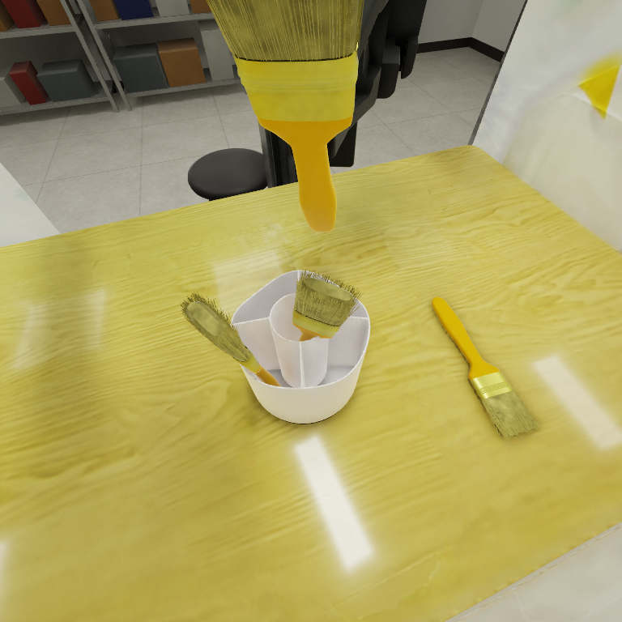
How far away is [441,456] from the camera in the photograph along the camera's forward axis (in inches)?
11.61

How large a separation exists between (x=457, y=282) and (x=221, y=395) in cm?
34.8

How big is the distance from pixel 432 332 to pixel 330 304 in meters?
0.240

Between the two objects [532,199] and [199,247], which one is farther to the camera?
[532,199]

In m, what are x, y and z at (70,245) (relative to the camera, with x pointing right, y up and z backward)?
(-0.387, 0.105, -0.479)

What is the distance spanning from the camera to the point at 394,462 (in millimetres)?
292

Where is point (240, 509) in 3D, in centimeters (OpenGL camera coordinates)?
(-6.4, -18.2, -27.2)

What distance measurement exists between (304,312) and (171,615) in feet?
0.857

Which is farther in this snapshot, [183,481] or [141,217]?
[141,217]

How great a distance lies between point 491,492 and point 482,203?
1.494ft

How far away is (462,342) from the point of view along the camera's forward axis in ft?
1.167

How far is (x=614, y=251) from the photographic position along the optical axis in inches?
17.80

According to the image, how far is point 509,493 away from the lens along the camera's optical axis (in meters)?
0.276

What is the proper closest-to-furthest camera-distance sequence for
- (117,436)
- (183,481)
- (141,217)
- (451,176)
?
(183,481)
(117,436)
(141,217)
(451,176)

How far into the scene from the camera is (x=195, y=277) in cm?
43.6

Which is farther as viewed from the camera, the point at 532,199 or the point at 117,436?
the point at 532,199

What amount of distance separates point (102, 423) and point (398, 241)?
456 millimetres

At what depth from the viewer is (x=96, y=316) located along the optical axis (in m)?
0.399

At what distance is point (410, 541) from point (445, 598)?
41mm

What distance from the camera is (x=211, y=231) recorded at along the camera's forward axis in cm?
49.4

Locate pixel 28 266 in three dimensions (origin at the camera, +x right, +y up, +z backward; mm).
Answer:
(-431, 67, -454)

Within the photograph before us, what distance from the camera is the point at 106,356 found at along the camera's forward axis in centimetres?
36.4

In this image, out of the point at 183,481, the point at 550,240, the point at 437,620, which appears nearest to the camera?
the point at 437,620
